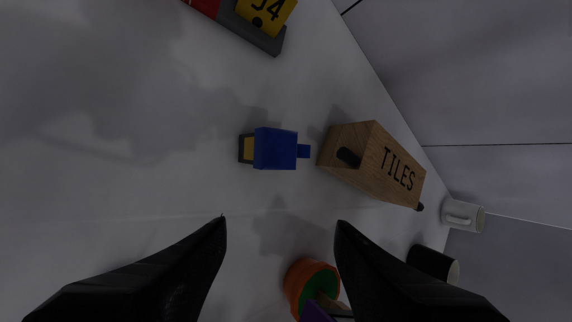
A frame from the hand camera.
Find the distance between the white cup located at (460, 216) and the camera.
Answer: 58.8 centimetres
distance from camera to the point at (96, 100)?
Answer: 17.6 centimetres
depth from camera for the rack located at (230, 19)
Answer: 22.1 centimetres
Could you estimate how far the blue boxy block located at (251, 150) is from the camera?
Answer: 21.4 centimetres
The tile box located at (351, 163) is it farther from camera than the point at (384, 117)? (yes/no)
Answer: No
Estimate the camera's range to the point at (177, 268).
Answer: 6.6 centimetres
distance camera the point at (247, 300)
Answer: 27.1 centimetres
